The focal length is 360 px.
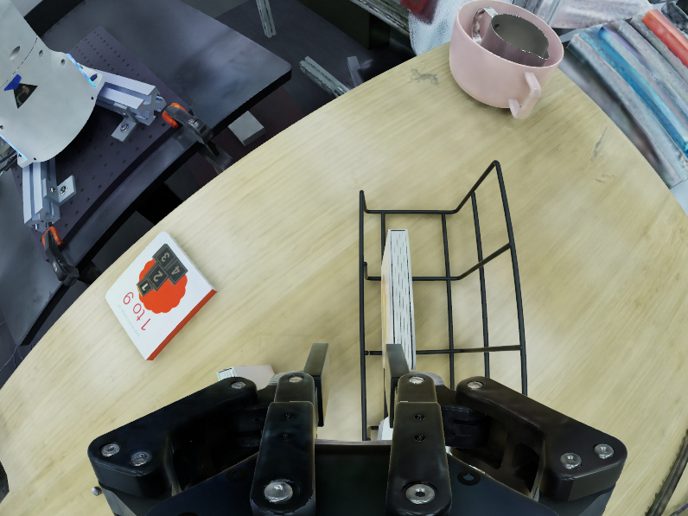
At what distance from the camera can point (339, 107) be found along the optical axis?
1.252 ft

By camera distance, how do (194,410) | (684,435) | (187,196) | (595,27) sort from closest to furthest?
1. (194,410)
2. (684,435)
3. (595,27)
4. (187,196)

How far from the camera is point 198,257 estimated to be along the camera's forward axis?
0.338 metres

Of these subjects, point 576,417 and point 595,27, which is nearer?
point 576,417

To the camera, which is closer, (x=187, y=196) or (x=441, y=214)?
(x=441, y=214)

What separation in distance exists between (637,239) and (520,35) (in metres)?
0.282

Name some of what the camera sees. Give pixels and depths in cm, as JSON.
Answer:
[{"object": "white booklet", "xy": [178, 289], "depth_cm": 31.6}, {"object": "pink cup", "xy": [492, 89], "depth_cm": 33.3}, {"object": "black wire rack", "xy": [519, 308], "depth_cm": 20.1}, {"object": "book", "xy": [646, 111], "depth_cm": 35.1}]

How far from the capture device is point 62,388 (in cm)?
30.4

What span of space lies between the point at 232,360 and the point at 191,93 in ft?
1.312

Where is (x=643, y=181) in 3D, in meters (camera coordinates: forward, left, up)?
(0.345, -0.391, 0.109)

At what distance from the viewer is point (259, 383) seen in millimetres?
247

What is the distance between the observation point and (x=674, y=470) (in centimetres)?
23.0

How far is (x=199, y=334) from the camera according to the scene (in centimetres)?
31.6

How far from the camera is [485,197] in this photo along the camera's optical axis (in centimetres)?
34.3

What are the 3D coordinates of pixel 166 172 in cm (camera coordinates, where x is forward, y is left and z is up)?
(43.7, 24.3, 11.8)

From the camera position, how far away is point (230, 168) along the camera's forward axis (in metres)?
0.366

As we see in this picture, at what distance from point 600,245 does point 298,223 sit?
32.8 cm

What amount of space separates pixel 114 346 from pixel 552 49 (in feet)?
1.943
